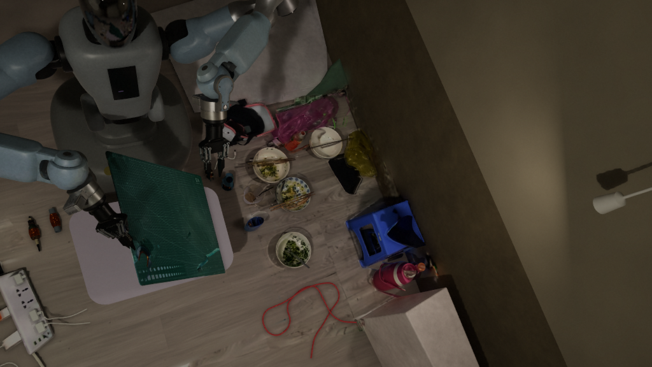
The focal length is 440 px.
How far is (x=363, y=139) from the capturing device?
100.71 inches

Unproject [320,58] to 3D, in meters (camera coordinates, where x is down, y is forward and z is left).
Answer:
(-0.771, 2.749, 0.034)

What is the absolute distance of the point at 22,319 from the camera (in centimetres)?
179.2

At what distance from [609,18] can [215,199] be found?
1.561 metres

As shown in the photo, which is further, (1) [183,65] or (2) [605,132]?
(1) [183,65]

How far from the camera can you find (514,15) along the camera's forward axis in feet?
5.050

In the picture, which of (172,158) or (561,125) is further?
(172,158)

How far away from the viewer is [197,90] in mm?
2405

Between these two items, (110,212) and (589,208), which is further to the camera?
(589,208)

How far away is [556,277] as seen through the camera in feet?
5.338

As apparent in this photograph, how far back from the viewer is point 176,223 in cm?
161.0

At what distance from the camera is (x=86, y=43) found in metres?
1.237

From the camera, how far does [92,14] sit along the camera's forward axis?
3.500ft

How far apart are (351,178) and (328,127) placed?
320mm

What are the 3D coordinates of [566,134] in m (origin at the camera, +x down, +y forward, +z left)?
(-0.163, 1.464, -0.793)

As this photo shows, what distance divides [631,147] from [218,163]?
48.32 inches

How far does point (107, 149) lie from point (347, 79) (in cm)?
139.6
